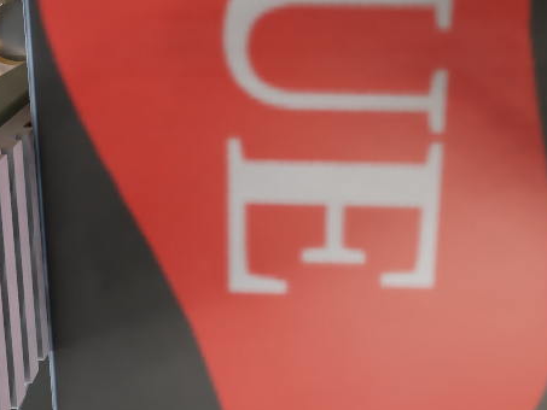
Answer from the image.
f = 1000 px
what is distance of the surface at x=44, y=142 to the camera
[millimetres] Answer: 87 mm
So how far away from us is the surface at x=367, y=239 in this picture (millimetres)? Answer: 89 mm
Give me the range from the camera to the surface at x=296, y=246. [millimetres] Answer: 90 mm
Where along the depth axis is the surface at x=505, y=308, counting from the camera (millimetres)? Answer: 91 mm
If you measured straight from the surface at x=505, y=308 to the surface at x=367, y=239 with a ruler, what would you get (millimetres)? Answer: 14 mm
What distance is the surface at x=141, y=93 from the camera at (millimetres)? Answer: 85 mm
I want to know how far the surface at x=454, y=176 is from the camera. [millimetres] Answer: 87 mm
